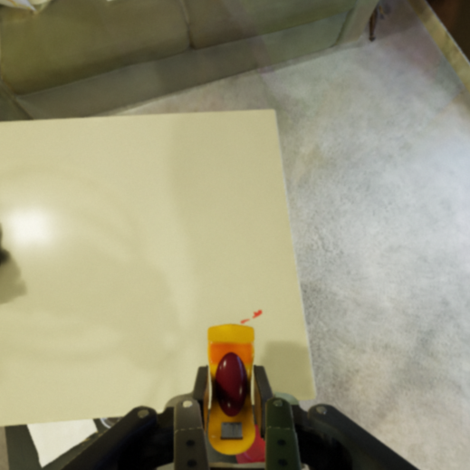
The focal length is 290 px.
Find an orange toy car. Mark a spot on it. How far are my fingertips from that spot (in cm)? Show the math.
Where the fingertips would meet: pixel (230, 381), depth ~ 18.0 cm
Orange toy car: pixel (229, 426), depth ~ 16.4 cm
Ahead = object depth - fingertip depth = 16.4 - 18.0 = -1.6 cm
Right of the fingertips ~ -0.1 cm
Down from the fingertips ~ 1.7 cm
Distance = sqrt(ahead**2 + right**2 + down**2) = sqrt((-1.6)**2 + (-0.1)**2 + 1.7**2) = 2.3 cm
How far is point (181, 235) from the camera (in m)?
0.253
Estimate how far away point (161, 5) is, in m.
1.253
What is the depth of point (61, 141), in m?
0.274
